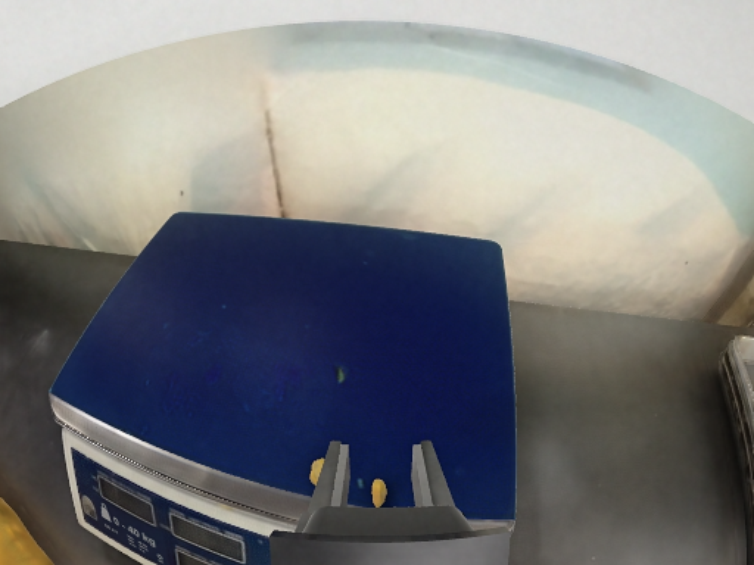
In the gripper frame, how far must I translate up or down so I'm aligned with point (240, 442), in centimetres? The up/down move of the end effector in its own frame that lines it up with point (240, 442) is 2.0 centimetres down.
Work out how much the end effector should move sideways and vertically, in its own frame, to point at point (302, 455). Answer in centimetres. The in-plane displacement from the gripper axis to point (302, 455) amounts to 4.1 centimetres left and 2.3 centimetres down.
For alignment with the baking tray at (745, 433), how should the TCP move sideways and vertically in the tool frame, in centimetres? Roughly 39.7 centimetres right and 10.0 centimetres down.
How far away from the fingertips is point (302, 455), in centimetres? Estimated at 5.8 centimetres.
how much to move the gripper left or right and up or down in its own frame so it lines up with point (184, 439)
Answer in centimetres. It's 11.2 centimetres left and 2.2 centimetres down in the gripper's frame.
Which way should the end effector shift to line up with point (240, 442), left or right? Looks like left.
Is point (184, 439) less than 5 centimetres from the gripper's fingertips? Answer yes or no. no
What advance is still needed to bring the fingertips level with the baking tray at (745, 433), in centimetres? Still 7.0 centimetres.
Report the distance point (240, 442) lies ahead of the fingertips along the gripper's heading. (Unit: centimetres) 3.8 centimetres in the pointing direction.
